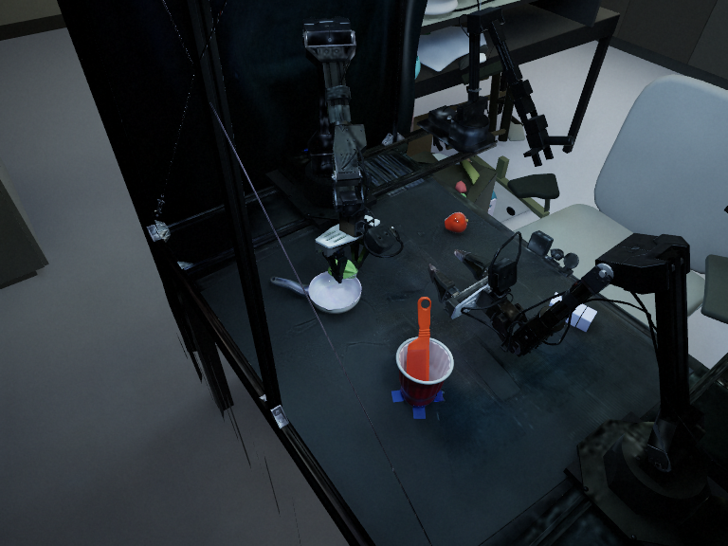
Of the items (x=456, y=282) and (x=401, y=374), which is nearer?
(x=401, y=374)

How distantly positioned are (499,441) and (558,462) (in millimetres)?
104

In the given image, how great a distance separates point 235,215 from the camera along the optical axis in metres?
0.602

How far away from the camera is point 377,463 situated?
0.892 metres

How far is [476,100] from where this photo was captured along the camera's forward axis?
1516mm

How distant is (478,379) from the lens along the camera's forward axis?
101.5cm

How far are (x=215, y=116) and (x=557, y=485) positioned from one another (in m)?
0.786

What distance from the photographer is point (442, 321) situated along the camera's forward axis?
111.6cm

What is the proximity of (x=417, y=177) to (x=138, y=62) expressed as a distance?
768mm

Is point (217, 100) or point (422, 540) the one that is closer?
point (217, 100)

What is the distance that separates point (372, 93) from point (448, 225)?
46.2 centimetres

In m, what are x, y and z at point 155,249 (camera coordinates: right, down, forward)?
(-0.508, -0.057, 1.261)

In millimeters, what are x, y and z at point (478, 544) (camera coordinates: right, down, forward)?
(177, 422, 802)

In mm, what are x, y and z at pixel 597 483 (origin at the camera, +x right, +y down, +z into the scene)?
(382, 345, 844)

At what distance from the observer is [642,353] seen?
42.03 inches

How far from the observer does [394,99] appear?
1.478m

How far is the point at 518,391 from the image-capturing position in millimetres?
997

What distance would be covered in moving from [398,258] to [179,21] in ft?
2.246

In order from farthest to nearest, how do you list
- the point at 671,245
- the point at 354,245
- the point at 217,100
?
1. the point at 354,245
2. the point at 671,245
3. the point at 217,100

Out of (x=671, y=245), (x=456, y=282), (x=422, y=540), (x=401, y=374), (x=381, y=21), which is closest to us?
(x=671, y=245)

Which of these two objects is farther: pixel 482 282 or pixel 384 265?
pixel 384 265

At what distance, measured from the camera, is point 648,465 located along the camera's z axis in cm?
77.1

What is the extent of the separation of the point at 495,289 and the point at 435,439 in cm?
28.9
